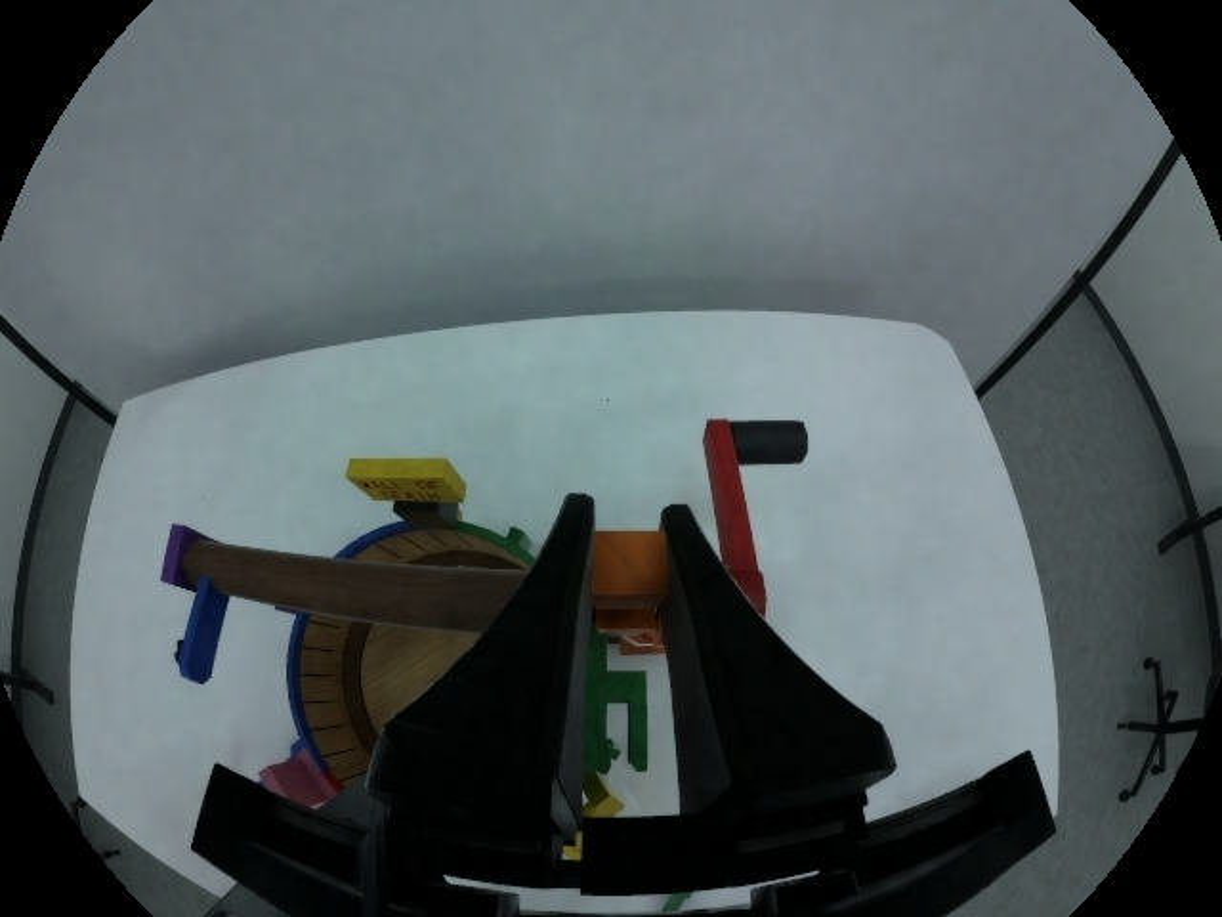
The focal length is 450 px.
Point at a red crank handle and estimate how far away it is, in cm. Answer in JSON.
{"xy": [764, 444], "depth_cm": 19.2}
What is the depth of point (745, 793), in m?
0.039
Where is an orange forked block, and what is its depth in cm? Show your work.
Position in the image: (632, 566)
Endpoints: (591, 583), (667, 583)
Size in the image = 667 − 591 = 76 px
True size ≈ 1.6 cm
Distance from the camera = focal length × true size ÷ size in the image = 450 × 1.6 ÷ 76 = 9.5 cm
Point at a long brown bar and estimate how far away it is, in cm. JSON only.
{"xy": [478, 600], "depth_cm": 14.8}
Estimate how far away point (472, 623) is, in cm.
14.8
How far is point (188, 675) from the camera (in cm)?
12.2
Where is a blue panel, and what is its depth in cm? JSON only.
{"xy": [312, 656], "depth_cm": 22.1}
